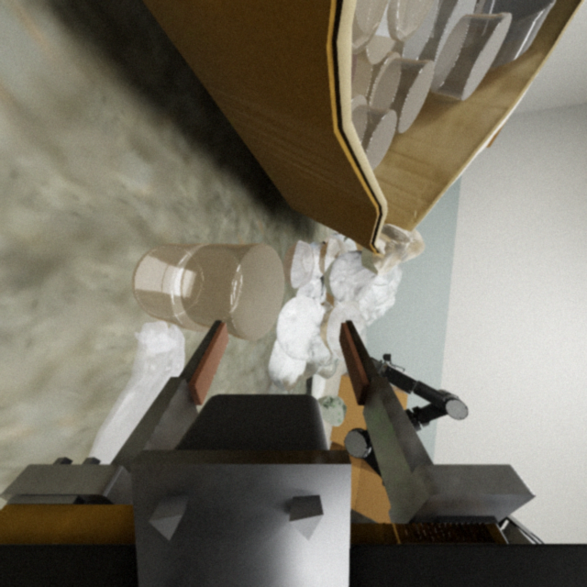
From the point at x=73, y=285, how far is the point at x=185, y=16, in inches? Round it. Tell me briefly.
Approximately 8 inches.
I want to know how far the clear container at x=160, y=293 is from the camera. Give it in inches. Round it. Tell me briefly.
About 7 inches from the camera.
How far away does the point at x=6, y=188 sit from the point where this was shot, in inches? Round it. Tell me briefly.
Its depth is about 5 inches.
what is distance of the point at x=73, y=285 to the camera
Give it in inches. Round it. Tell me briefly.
It's 6 inches away.
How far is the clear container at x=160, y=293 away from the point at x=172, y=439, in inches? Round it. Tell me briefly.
My estimate is 6 inches.
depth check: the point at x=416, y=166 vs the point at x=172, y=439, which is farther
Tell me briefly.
Looks like the point at x=416, y=166.
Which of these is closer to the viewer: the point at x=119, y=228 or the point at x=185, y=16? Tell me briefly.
The point at x=185, y=16 is nearer the lens.
